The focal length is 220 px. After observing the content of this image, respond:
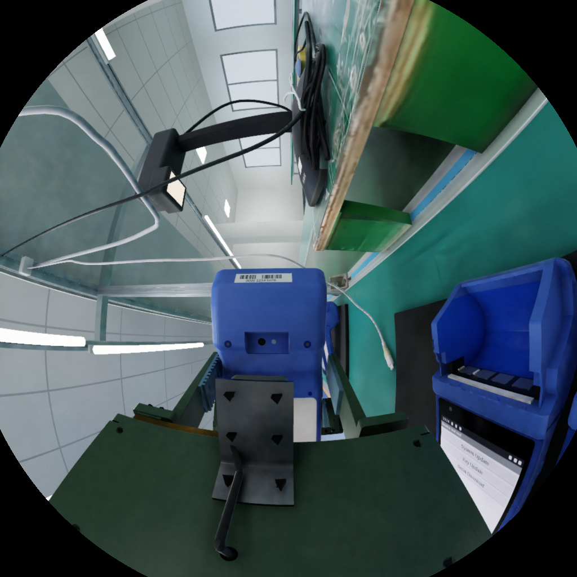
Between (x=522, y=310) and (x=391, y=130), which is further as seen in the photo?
(x=391, y=130)

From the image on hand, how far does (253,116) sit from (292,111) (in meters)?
0.048

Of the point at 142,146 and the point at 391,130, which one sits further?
the point at 142,146

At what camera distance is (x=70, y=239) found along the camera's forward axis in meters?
0.438

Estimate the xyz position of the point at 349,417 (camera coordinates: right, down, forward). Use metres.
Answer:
(0.034, 0.072, 0.106)

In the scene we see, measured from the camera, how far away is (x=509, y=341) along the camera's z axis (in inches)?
3.04

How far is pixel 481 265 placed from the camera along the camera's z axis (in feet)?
0.397

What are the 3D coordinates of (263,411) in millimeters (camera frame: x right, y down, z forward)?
(-9, 42, 67)

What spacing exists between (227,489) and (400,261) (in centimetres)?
28.4

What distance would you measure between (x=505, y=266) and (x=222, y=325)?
7.67 inches

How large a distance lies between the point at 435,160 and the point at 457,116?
102 millimetres

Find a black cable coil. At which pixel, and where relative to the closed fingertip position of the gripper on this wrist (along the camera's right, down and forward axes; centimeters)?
(315, 154), offset (3.5, -18.0, -0.5)

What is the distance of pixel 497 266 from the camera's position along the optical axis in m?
0.104

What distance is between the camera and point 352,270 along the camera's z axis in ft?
1.557

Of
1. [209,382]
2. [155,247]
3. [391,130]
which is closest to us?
[209,382]

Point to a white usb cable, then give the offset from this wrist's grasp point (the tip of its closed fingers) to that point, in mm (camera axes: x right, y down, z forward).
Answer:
(241, 256), offset (-44, -101, 87)

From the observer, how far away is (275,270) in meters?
0.152

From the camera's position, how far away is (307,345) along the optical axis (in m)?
0.133

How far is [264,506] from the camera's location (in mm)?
47
